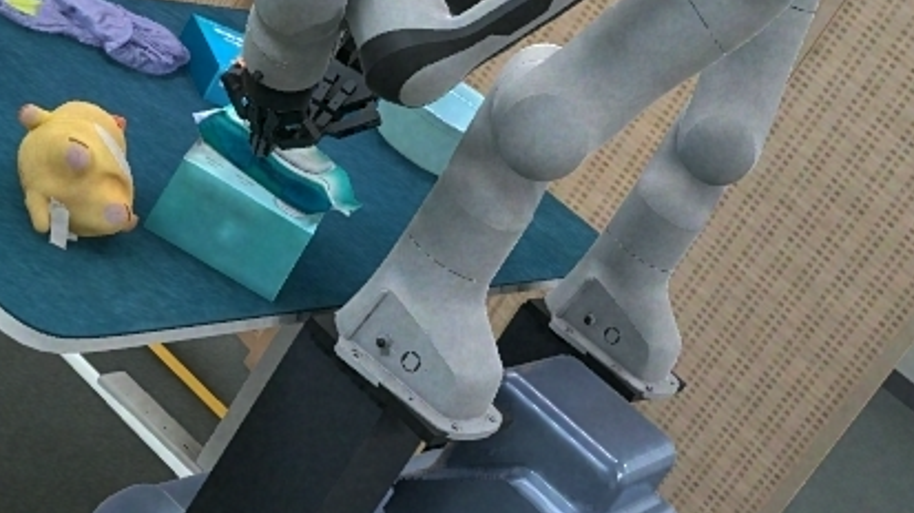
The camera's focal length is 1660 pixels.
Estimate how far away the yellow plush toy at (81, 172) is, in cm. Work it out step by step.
Physical span ≈ 10.6 cm
Edge pixels: (20, 179), (128, 167)
Span in pixels = √((128 − 20)² + (179 − 167)²) = 109 px
Depth = focal length × physical span ÷ span in pixels = 1660 × 10.6 ÷ 109 = 161.4 cm
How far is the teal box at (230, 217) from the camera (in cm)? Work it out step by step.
Physical span ≈ 16.2 cm
Edge pixels: (168, 180), (298, 258)
Span in pixels = √((298 − 168)² + (258 − 180)²) = 152 px
Depth = focal length × physical span ÷ span in pixels = 1660 × 16.2 ÷ 152 = 176.9 cm
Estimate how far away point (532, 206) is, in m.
1.816
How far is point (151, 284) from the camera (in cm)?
171.1
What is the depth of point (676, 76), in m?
1.723
